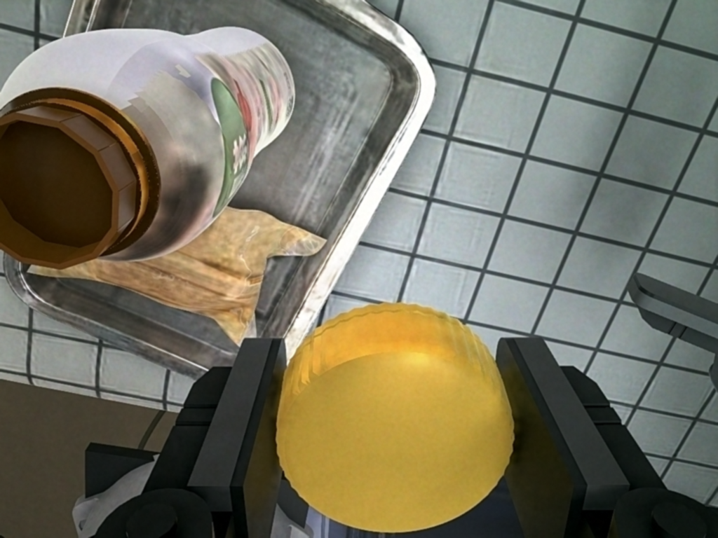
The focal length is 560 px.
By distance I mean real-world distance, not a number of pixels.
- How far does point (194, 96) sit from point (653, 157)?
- about 11.4 inches
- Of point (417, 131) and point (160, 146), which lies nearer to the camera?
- point (160, 146)
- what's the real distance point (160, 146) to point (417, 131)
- about 7.8 inches
